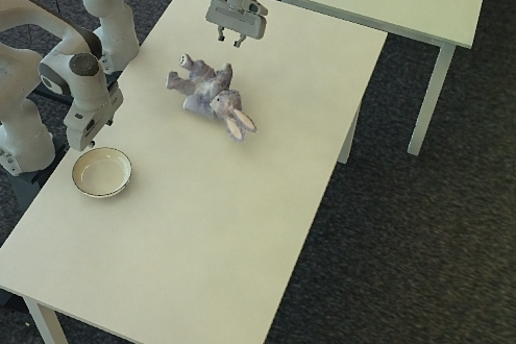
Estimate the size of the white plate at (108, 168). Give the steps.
Real size ≈ 17.6 cm
Edges: (82, 192), (122, 152)
Apparent size = √((122 − 82)² + (192 − 152)²) = 57 px
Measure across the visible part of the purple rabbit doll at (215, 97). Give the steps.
Real size ≈ 18.0 cm
Edges: (203, 116), (233, 72)
Apparent size = √((233 − 203)² + (116 − 72)²) = 53 px
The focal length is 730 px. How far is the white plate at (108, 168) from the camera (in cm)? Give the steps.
Distance = focal length × real size / apparent size = 730 × 17.6 / 57 = 225.4 cm
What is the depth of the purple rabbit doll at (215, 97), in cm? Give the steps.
Distance = focal length × real size / apparent size = 730 × 18.0 / 53 = 247.9 cm
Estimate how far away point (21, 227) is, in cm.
214.5
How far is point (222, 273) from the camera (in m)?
2.072
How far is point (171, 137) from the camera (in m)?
2.366
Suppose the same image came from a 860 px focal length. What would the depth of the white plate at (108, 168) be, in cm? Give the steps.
Distance = focal length × real size / apparent size = 860 × 17.6 / 57 = 265.5 cm
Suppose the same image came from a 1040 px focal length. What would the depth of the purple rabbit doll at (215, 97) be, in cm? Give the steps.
Distance = focal length × real size / apparent size = 1040 × 18.0 / 53 = 353.2 cm
